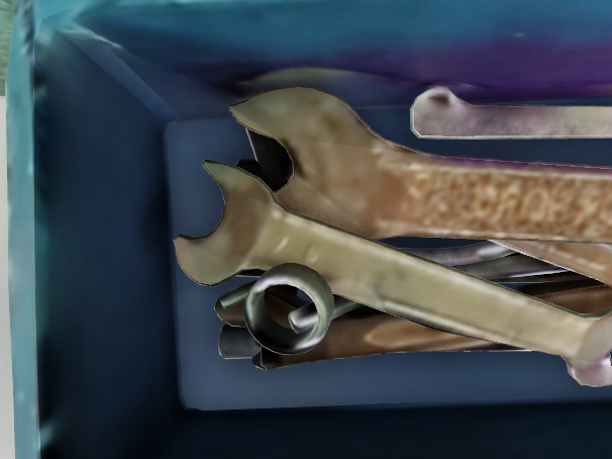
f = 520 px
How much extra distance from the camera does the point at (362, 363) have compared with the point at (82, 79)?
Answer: About 0.042 m.
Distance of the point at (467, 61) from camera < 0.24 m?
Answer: Yes.
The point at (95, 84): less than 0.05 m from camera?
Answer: No.
